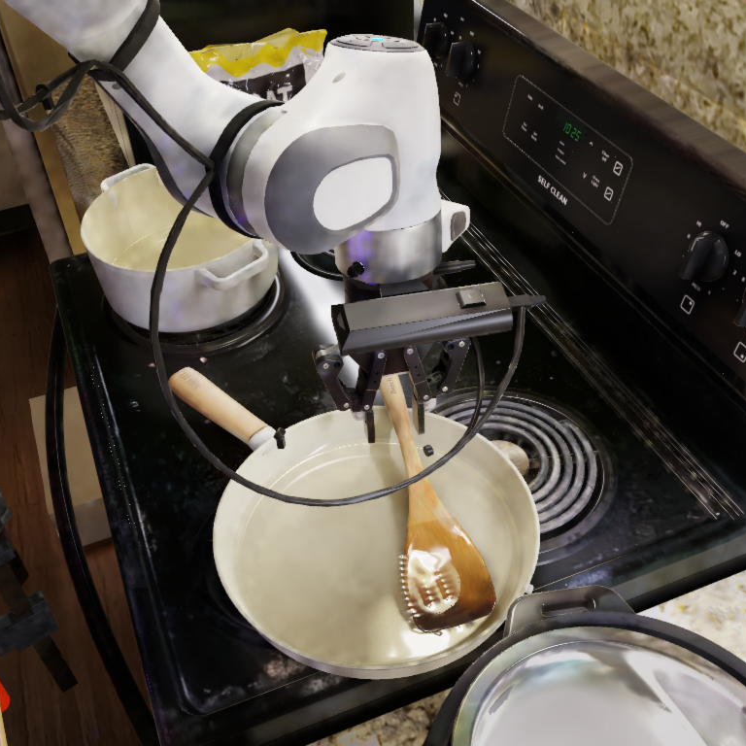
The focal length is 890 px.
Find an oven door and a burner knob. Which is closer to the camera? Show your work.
Oven door: pixel (104, 646), depth ≈ 86.1 cm
Burner knob: pixel (702, 253), depth ≈ 76.6 cm
Compare the depths: 76.6 < 86.1
Closer: burner knob
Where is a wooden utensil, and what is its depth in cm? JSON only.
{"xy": [458, 549], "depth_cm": 80.1}
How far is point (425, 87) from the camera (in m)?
0.629
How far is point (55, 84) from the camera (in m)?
0.527
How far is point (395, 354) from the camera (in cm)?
77.3
